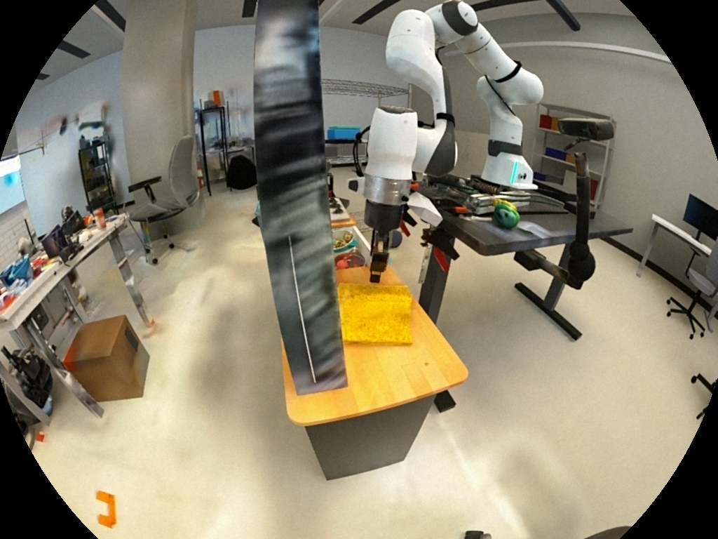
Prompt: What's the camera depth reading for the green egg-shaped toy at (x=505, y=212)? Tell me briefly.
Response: 537 mm, roughly.

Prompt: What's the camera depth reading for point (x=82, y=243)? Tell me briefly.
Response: 635 mm, roughly.

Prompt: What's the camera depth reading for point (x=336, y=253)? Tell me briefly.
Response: 871 mm, roughly.

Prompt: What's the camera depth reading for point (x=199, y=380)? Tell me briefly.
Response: 937 mm, roughly.

